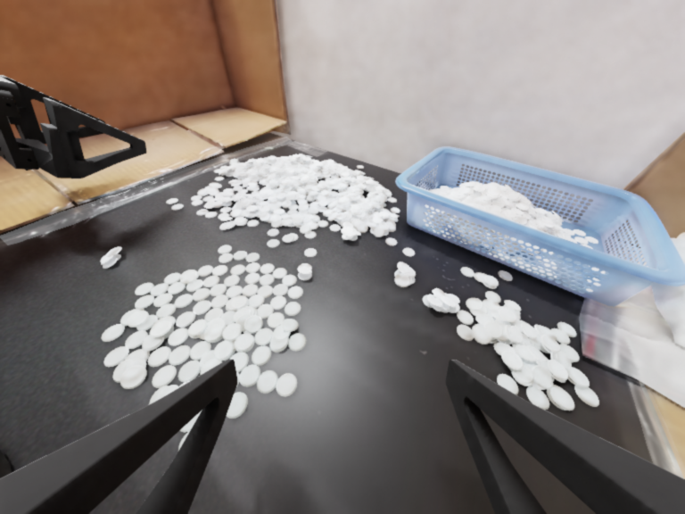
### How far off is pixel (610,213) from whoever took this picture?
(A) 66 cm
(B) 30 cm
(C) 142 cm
B

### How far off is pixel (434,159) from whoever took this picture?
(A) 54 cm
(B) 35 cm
B

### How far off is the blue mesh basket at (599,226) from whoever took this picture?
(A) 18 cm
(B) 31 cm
B

